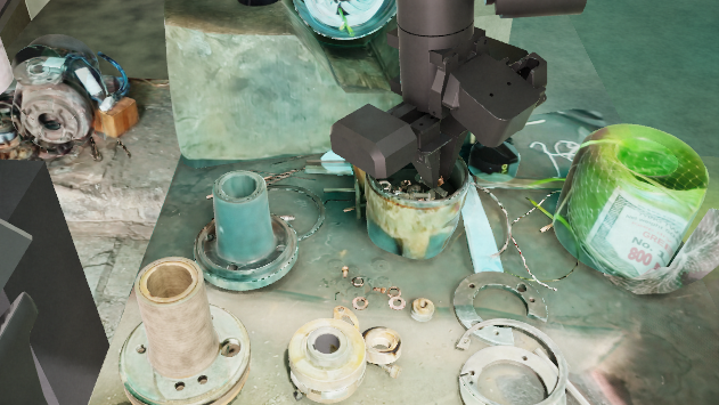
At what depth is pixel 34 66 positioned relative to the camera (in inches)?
71.79

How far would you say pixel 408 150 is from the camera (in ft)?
1.567

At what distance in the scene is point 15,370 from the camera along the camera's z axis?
0.127 metres

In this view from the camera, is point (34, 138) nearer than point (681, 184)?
No

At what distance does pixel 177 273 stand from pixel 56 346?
0.401 m

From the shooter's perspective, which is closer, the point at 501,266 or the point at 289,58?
the point at 501,266

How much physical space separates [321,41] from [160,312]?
1.493 feet

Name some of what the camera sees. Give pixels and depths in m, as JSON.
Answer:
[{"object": "tan pulley flange", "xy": [329, 346], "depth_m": 0.498}, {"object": "flanged cylindrical sleeve", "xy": [176, 348], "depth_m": 0.427}, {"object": "teal flanged pipe housing", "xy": [258, 237], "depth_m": 0.554}, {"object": "brown ring", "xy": [389, 337], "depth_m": 0.524}, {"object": "black cap", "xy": [504, 167], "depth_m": 0.680}]

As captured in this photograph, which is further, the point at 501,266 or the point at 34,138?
the point at 34,138

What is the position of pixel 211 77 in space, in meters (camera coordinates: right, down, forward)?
(-0.146, -0.124, 0.635)

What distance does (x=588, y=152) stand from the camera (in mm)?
574

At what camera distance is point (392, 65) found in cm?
71.5

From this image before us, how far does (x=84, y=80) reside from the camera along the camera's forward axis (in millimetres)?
1983

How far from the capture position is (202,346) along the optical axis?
43.9 centimetres

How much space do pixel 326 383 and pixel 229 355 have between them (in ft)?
0.249

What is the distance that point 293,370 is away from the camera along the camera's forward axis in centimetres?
47.7

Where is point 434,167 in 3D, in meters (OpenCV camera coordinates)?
(0.064, -0.030, 0.547)

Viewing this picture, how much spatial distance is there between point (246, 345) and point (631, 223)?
33.7 cm
